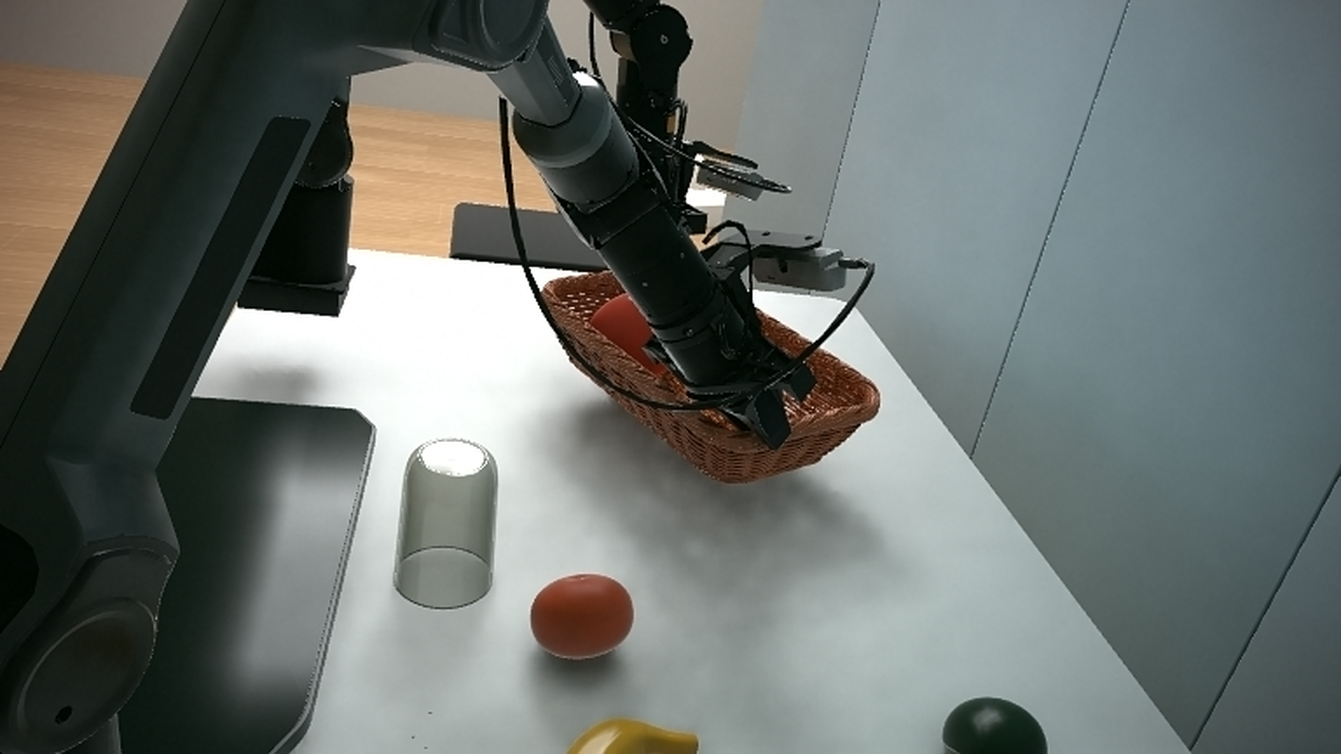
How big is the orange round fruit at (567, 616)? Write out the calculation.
True span ≈ 6.4 cm
Edges: (530, 616), (633, 616)
Span in the image = 633 - 530 = 103 px
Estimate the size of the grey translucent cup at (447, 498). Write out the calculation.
True span ≈ 11.2 cm
Edges: (441, 608), (451, 438)
Span in the image = √((451 - 441)² + (608 - 438)²) = 170 px
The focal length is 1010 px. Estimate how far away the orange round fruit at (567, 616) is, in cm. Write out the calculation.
Depth = focal length · true span / span in the image = 1010 · 6.4 / 103 = 62.8 cm
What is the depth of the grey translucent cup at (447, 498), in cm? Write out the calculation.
Depth = focal length · true span / span in the image = 1010 · 11.2 / 170 = 66.5 cm
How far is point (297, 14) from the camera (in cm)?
33.8
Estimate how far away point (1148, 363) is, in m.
0.924
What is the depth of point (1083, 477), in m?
1.002
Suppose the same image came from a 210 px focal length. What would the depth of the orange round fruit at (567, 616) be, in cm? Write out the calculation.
Depth = focal length · true span / span in the image = 210 · 6.4 / 103 = 13.0 cm
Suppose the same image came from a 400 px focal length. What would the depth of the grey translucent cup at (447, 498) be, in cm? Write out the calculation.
Depth = focal length · true span / span in the image = 400 · 11.2 / 170 = 26.4 cm
